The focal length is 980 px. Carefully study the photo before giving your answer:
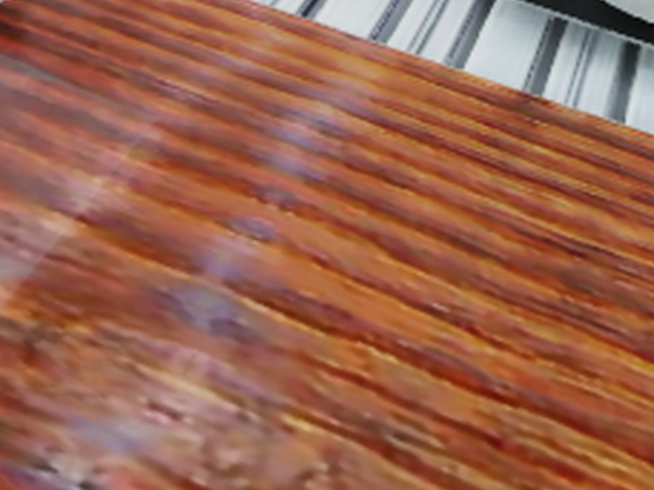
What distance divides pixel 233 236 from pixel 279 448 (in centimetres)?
9.3

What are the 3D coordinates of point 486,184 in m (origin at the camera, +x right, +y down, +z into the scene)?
(0.067, -0.027, 0.438)

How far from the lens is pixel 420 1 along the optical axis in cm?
53.7

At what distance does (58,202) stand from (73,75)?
81 mm

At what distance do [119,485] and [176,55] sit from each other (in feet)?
0.74

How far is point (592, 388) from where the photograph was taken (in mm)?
372

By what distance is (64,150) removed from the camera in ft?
1.28

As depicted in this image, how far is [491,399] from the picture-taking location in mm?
357

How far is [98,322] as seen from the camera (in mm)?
337

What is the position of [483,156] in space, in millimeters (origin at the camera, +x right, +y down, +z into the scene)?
(69, -40, 451)

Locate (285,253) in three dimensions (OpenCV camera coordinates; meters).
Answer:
(-0.017, 0.003, 0.381)

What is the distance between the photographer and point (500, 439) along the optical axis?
346 mm

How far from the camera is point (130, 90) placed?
42.7 cm

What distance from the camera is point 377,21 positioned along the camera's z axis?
51.4 centimetres

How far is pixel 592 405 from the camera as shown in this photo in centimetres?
36.6
